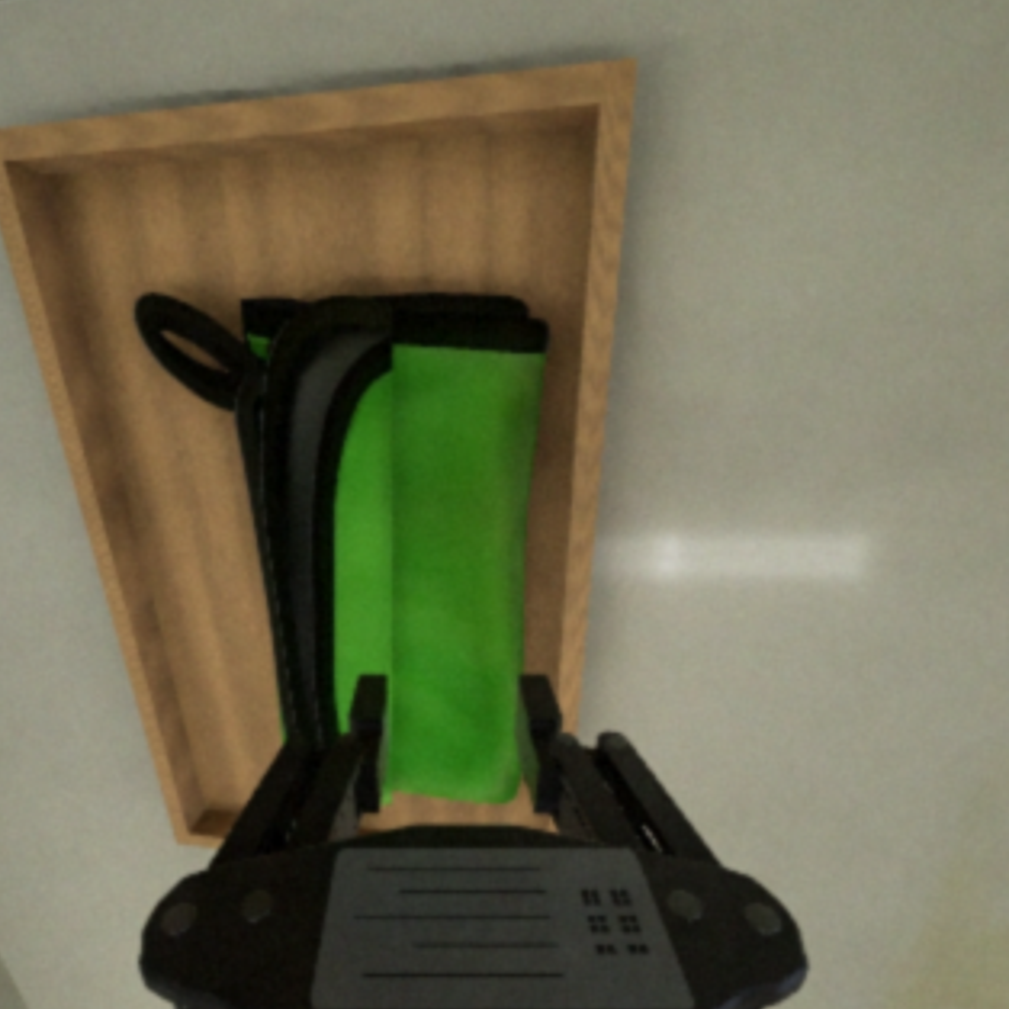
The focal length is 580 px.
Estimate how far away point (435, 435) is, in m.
0.193
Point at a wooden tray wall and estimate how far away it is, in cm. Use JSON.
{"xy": [104, 139], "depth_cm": 16.9}
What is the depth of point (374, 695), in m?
0.137
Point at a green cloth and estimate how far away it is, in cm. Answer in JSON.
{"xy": [403, 538], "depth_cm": 21.2}
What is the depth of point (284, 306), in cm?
18.7
